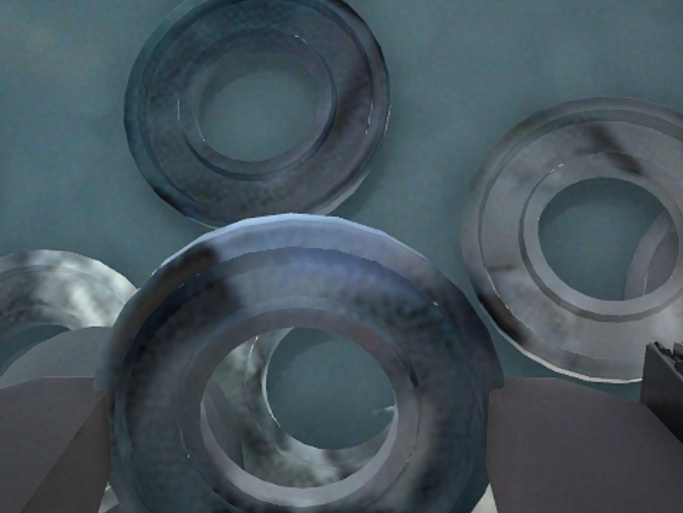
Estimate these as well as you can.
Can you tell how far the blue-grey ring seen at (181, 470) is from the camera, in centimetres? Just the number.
11.5
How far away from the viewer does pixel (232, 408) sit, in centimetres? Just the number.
15.3
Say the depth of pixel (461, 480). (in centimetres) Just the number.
11.5
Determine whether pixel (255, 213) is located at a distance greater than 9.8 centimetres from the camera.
Yes.
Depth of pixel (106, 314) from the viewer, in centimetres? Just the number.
16.6
